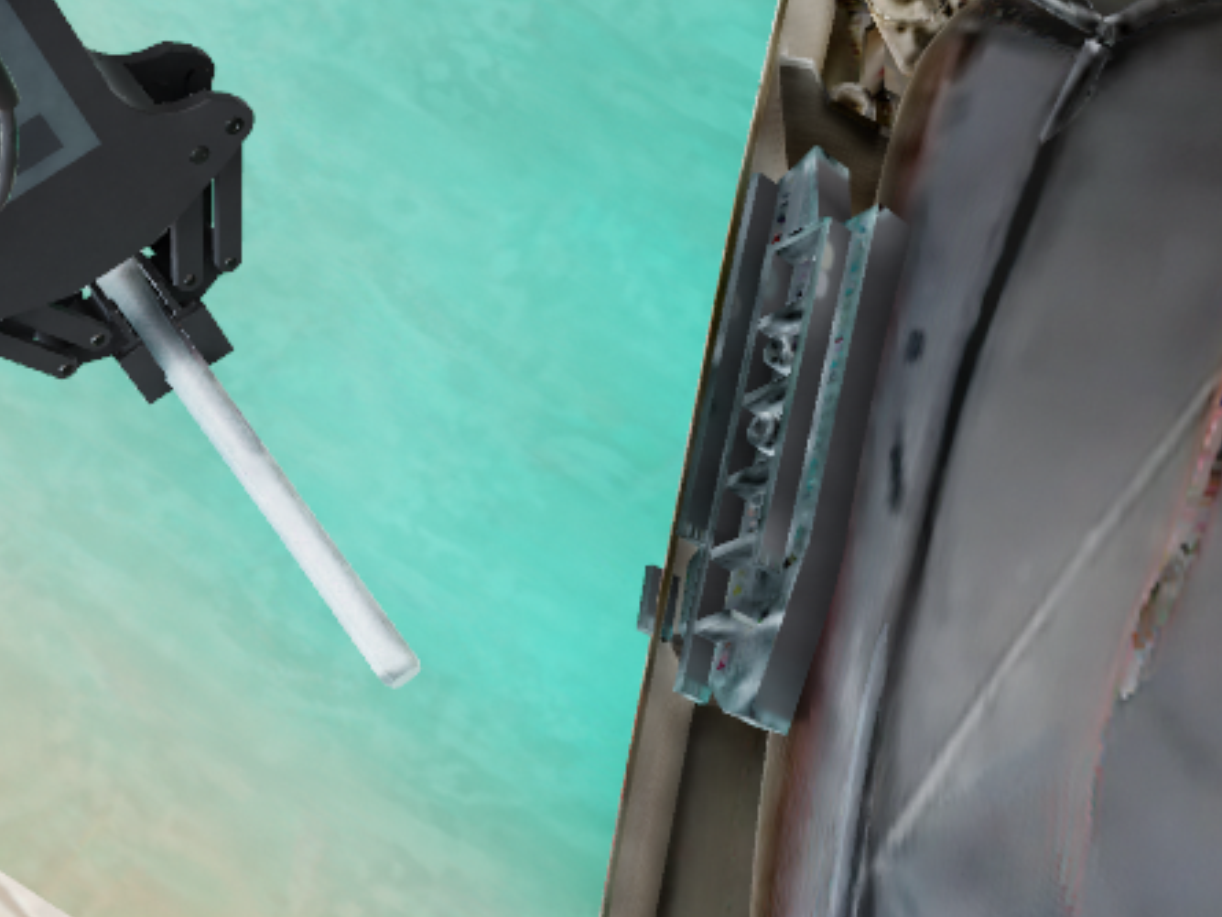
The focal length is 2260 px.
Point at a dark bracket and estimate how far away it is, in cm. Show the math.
Pixel: (770, 605)
Opposite edges: (700, 419), (861, 453)
Span in pixels = √((861 − 700)² + (453 − 419)²) = 165 px
True span ≈ 3.7 cm
Distance from the camera = focal length × true span ÷ span in pixels = 2260 × 3.7 ÷ 165 = 50.7 cm
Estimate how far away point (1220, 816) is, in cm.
41.2
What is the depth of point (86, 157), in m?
0.491
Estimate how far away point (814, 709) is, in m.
0.485
